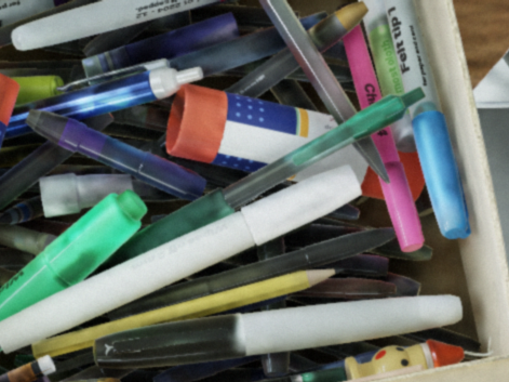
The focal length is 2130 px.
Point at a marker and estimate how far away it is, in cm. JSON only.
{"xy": [311, 319], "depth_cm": 77.3}
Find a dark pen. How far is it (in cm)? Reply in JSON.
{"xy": [182, 187], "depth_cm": 79.5}
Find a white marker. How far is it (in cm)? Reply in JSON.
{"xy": [172, 253], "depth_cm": 77.6}
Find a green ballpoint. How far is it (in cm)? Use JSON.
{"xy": [286, 166], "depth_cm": 77.5}
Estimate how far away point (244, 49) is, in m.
0.807
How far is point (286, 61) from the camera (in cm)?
80.3
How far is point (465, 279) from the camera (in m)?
0.830
